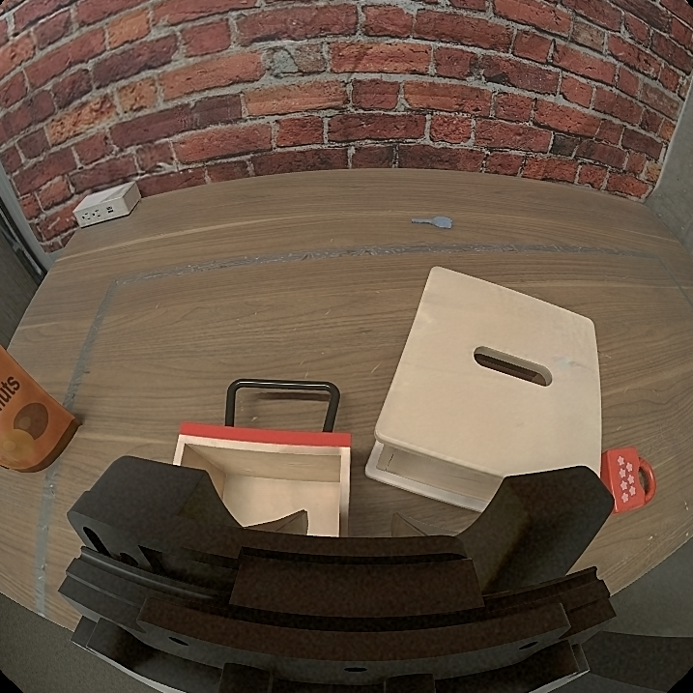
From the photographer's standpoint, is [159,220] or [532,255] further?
[159,220]

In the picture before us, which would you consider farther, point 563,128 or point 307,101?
point 563,128

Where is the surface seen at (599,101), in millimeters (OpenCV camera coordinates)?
(554, -528, 421)

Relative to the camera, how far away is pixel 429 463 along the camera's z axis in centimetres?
20.7

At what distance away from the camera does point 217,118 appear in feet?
1.53

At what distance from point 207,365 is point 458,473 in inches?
10.40

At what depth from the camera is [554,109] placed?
467mm

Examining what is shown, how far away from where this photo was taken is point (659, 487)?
0.23 meters

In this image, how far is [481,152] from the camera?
0.56m

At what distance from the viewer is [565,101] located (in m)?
0.45

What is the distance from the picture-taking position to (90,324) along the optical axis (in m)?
0.36

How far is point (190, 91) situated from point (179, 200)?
0.702 ft

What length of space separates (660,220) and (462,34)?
75.0 cm

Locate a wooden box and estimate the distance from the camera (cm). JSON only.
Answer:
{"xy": [459, 441], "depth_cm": 17.2}

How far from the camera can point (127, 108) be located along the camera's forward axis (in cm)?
40.5

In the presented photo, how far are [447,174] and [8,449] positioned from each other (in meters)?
0.81

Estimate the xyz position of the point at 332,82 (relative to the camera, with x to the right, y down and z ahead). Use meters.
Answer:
(-0.024, -0.445, 0.433)

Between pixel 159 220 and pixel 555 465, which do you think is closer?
pixel 555 465
